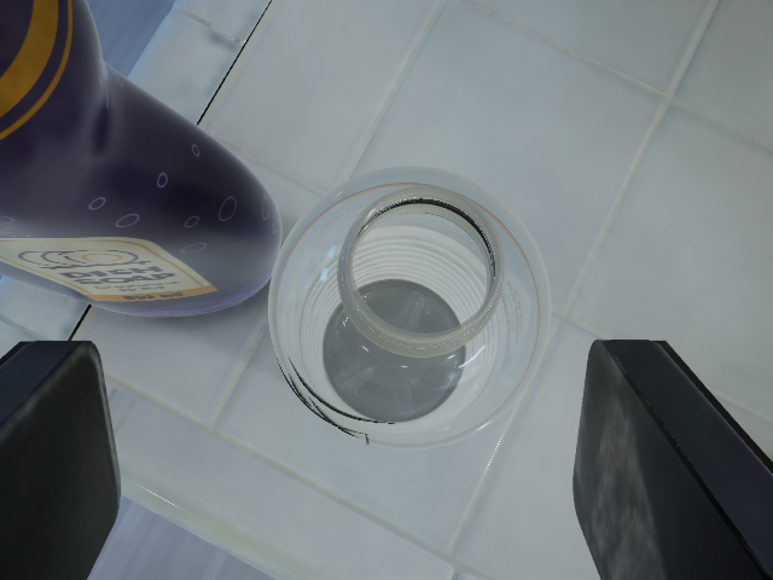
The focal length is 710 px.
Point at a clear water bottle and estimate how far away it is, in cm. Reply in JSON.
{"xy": [385, 268], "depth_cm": 26.9}
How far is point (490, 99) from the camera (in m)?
0.319
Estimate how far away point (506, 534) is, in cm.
28.9
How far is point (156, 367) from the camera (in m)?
0.298
